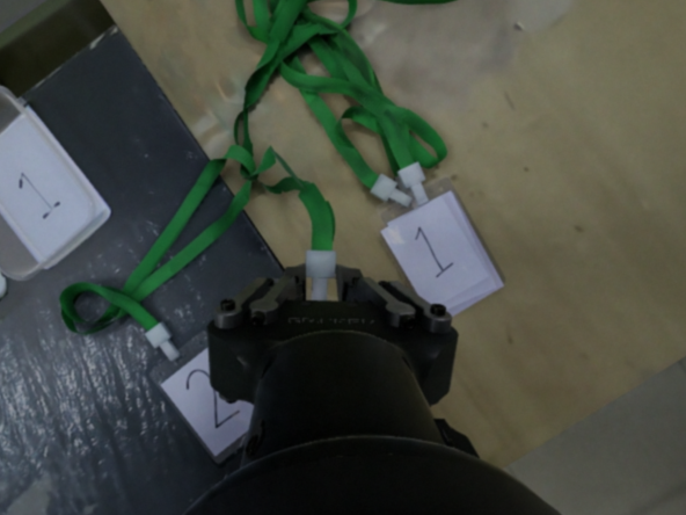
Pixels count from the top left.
the camera and the surface at (471, 333) less than 490 mm apart?
A: No
B: Yes
Answer: B: Yes
How far from the camera would you say the clear plastic tray near (15, 190) is?
A: 145 mm
B: 311 mm
Answer: B: 311 mm
Which is the more distant of the surface at (476, 427) and the surface at (398, 364)?
A: the surface at (398, 364)
B: the surface at (476, 427)
Answer: B: the surface at (476, 427)
Find the distance between the white badge near (445, 253) and the camera.
A: 226 mm
B: 154 mm
C: 331 mm
D: 485 mm
Answer: C: 331 mm
Give the depth of the surface at (452, 19) relative to the camera.
A: 336 mm
B: 696 mm
Answer: A: 336 mm
For this image, determine the depth of the surface at (606, 313).
A: 349 mm
B: 498 mm
Answer: A: 349 mm
Which has the larger depth value, the surface at (306, 368) or the surface at (60, 289)?
A: the surface at (306, 368)
B: the surface at (60, 289)
Answer: B: the surface at (60, 289)
